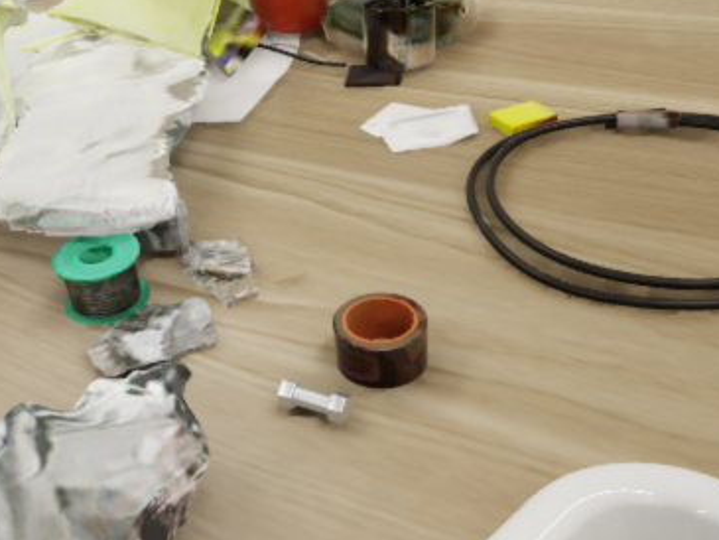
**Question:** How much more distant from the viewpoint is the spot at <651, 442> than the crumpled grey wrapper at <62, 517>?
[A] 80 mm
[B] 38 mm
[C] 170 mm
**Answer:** A

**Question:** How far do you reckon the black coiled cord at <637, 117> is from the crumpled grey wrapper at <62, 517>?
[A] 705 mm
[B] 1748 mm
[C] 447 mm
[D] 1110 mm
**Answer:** C

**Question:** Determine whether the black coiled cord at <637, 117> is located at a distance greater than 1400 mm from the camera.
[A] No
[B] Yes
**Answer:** A

